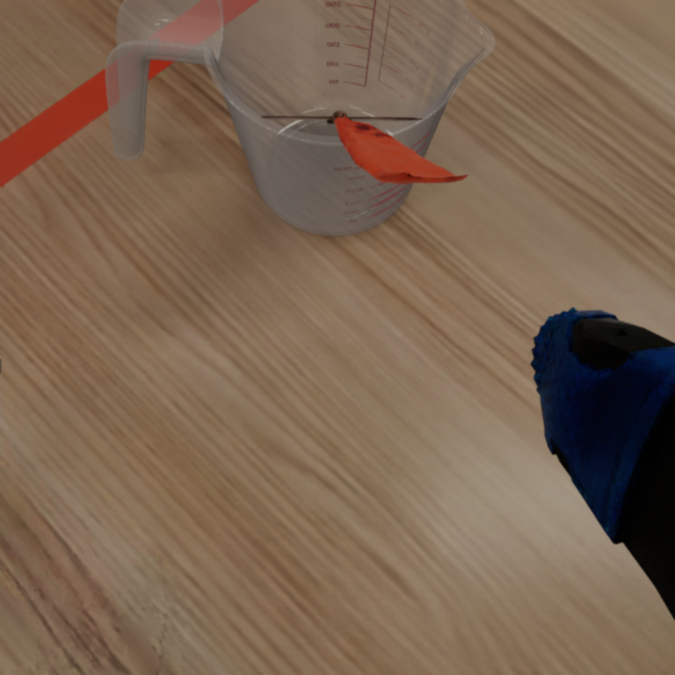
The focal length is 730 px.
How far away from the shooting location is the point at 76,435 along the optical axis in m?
0.289

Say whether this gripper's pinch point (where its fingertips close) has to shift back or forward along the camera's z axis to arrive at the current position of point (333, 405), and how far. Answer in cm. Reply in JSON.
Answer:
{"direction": "forward", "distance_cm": 17.3}

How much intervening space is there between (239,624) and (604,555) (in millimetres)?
140

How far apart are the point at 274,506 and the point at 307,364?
0.059 metres

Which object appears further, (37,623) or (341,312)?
(341,312)

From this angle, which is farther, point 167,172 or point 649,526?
point 167,172

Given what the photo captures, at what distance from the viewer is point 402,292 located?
314 millimetres

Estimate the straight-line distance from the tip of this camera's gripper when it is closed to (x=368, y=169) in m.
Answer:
0.042

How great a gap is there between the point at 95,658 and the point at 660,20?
391mm

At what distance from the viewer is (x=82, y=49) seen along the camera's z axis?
357 millimetres

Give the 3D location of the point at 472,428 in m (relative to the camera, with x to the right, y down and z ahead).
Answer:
(0.055, 0.037, 0.293)

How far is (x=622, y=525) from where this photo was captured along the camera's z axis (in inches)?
4.06

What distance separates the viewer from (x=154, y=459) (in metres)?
0.286

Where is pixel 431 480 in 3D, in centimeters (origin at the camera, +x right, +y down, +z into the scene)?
(3.7, 5.6, 28.6)

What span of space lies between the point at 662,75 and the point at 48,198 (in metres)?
0.300

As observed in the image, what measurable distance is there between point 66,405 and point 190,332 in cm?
5.7

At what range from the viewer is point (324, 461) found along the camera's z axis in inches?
11.31

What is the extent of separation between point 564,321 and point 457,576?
18.9 centimetres

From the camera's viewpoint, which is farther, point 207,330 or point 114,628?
point 207,330

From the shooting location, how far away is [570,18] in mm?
370

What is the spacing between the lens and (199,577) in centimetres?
27.1

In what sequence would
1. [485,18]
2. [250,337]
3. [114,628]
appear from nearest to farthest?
[114,628] → [250,337] → [485,18]

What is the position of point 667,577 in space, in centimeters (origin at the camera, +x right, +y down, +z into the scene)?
(4.4, 3.2, 9.6)

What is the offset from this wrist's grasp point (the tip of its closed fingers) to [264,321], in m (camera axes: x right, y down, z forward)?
(-0.020, -0.002, 0.185)

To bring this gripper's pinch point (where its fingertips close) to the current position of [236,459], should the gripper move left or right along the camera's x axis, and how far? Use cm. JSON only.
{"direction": "left", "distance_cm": 2.9}

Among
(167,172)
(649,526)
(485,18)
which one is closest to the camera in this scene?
(649,526)

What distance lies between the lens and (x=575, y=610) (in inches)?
10.61
